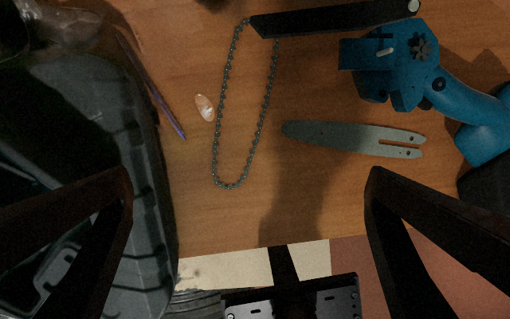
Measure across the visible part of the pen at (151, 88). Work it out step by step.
Actual span ≈ 15.2 cm
Edges: (116, 32), (185, 140)
Span in pixels = √((185 - 116)² + (140 - 32)²) = 128 px
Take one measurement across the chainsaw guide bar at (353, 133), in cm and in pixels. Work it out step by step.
Actual span ≈ 3.7 cm
Edges: (351, 151), (355, 123)
Span in pixels = √((355 - 351)² + (151 - 123)²) = 28 px
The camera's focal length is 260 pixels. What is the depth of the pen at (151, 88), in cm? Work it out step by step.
Depth = focal length × actual span / span in pixels = 260 × 15.2 / 128 = 30.9 cm
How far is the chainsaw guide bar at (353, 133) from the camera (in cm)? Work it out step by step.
Depth = focal length × actual span / span in pixels = 260 × 3.7 / 28 = 34.4 cm
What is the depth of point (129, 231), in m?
0.092
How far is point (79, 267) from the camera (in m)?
0.077
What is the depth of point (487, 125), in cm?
30.3
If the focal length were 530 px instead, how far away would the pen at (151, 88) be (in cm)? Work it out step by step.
Depth = focal length × actual span / span in pixels = 530 × 15.2 / 128 = 62.9 cm
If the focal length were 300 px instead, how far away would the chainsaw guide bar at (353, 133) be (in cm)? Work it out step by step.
Depth = focal length × actual span / span in pixels = 300 × 3.7 / 28 = 39.6 cm
